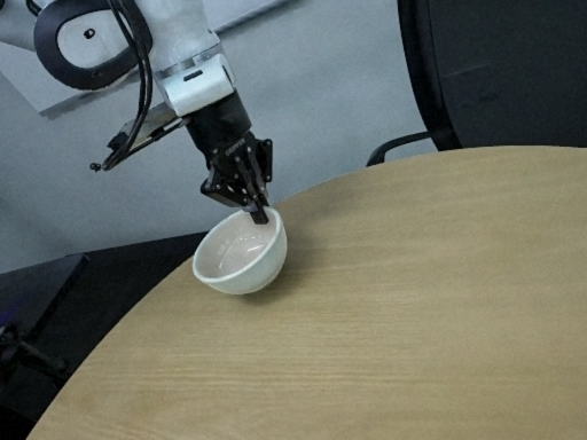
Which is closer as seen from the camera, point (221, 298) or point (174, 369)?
point (174, 369)

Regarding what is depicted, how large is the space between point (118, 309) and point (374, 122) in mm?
1500

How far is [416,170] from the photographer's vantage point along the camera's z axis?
62.4 centimetres

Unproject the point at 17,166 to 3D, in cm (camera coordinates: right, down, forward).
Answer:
(-130.3, -25.2, 210.9)

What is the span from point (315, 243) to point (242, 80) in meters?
0.962

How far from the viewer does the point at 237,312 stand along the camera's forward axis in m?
0.583

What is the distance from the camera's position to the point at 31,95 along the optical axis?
170.4 centimetres

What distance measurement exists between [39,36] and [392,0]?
939mm

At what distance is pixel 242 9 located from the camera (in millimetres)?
1231

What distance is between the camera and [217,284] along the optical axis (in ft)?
1.749

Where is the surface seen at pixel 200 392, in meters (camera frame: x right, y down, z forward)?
(-0.108, 0.199, 0.514)

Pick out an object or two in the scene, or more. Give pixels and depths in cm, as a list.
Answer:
- white bowl (233, 249): 63.1 cm

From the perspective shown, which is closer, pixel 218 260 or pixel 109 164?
pixel 109 164

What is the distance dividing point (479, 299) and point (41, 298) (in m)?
0.695

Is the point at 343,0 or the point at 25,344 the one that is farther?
the point at 343,0

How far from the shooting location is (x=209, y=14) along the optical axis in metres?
1.267

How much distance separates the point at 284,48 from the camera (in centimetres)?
130.6

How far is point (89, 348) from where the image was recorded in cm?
200.2
